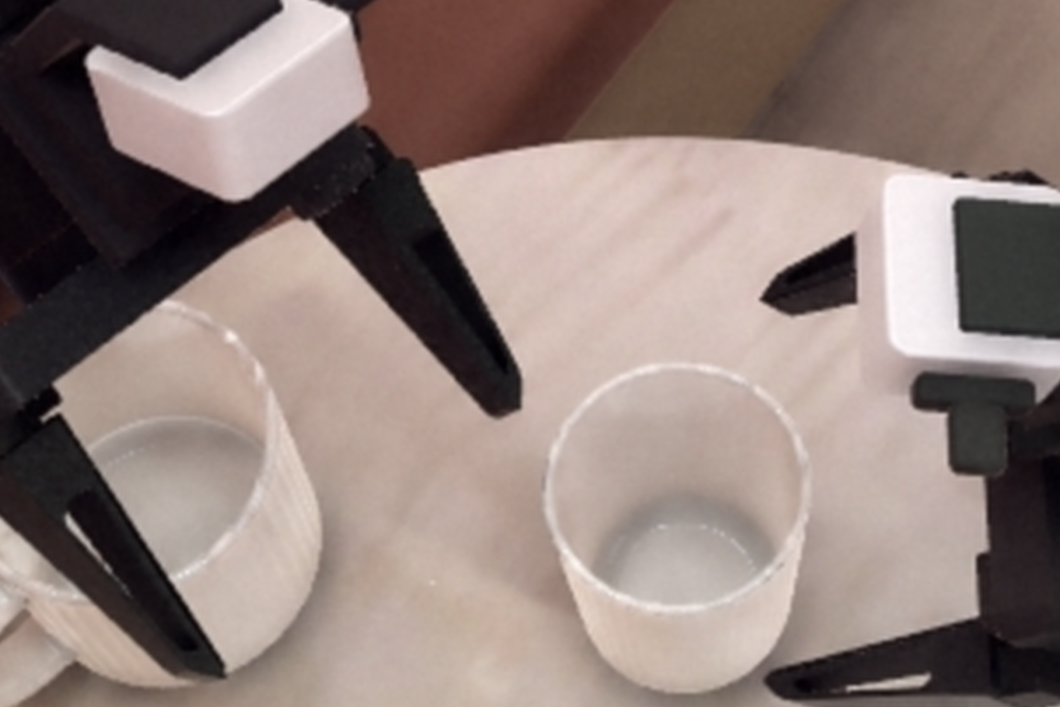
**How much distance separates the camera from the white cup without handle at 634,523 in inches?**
31.1 in

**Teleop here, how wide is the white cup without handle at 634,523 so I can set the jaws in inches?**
2.7 in

